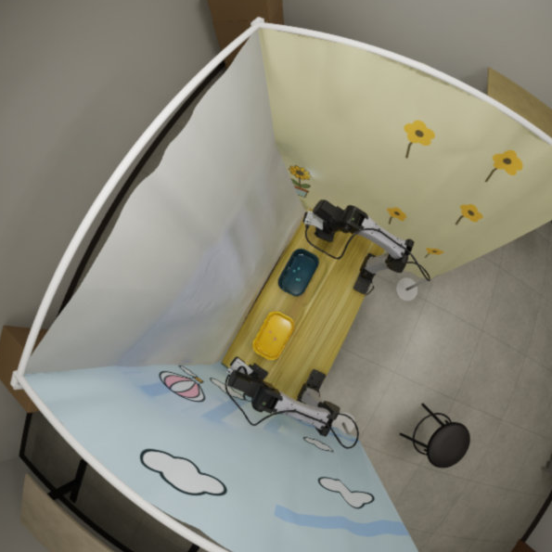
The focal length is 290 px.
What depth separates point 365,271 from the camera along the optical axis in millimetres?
1243

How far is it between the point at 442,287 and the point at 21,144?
3.209 m

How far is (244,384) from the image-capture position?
0.844 meters

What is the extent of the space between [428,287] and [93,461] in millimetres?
2281

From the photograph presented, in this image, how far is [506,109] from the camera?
0.422 metres

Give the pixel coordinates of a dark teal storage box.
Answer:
(294, 288)

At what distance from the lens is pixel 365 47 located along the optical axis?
0.478 metres

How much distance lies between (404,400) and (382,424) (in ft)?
0.792

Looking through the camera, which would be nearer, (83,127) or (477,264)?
(83,127)

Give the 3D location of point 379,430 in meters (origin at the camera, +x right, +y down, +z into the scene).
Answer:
(0.776, 1.151, 1.876)

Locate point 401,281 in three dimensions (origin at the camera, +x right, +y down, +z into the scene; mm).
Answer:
(952, 42, 2077)

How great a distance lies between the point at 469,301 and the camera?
6.571 ft

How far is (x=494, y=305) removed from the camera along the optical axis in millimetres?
1972

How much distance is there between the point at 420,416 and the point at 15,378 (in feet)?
7.749

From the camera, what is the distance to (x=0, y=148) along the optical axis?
43.29 inches

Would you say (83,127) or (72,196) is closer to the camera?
(83,127)

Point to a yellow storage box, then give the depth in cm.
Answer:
(282, 328), 136.4 cm

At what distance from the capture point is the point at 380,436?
186.4cm

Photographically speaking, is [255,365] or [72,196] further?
[72,196]
